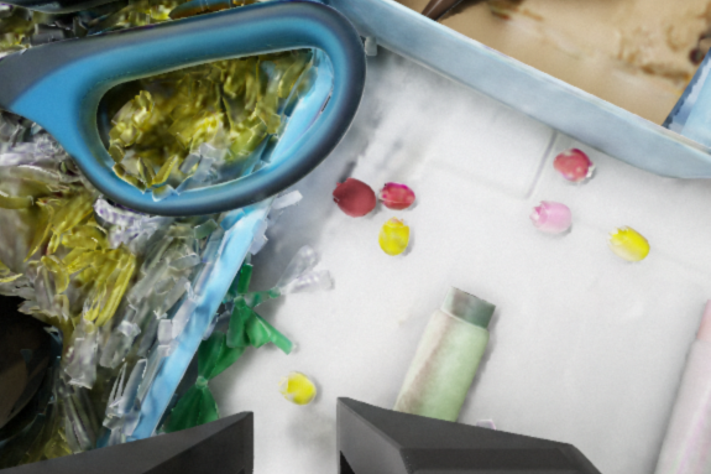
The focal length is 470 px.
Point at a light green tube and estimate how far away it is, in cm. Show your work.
Position in the image: (430, 371)
Opposite edges: (418, 346), (475, 370)
Span in pixels = √((475 - 418)² + (370 - 346)²) = 62 px
Actual span ≈ 1.6 cm
Depth = focal length · actual span / span in pixels = 470 · 1.6 / 62 = 12.1 cm
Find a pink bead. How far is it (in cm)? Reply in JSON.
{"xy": [550, 218], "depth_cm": 12.8}
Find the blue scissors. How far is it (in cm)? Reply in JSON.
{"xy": [50, 88], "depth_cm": 10.8}
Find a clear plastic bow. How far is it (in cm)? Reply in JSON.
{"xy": [302, 262], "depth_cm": 13.4}
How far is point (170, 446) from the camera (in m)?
0.066
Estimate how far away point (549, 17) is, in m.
0.128
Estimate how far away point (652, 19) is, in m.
0.127
